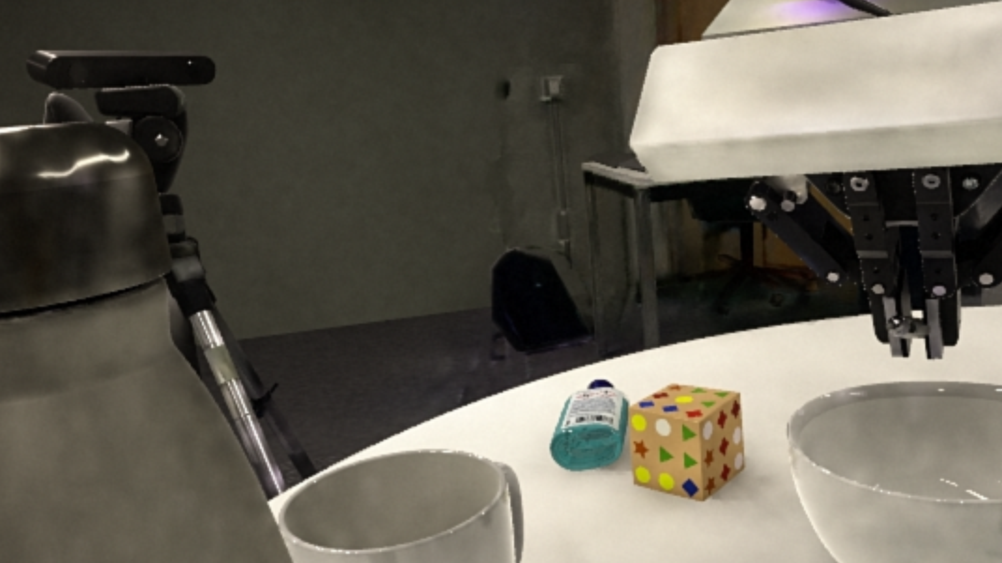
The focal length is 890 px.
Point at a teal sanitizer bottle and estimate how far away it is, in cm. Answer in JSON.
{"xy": [595, 440], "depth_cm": 60.2}
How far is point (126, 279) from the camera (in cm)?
14.9
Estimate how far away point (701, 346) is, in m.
0.871
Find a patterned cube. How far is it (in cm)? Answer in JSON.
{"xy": [670, 434], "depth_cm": 55.2}
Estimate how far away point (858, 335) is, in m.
0.866
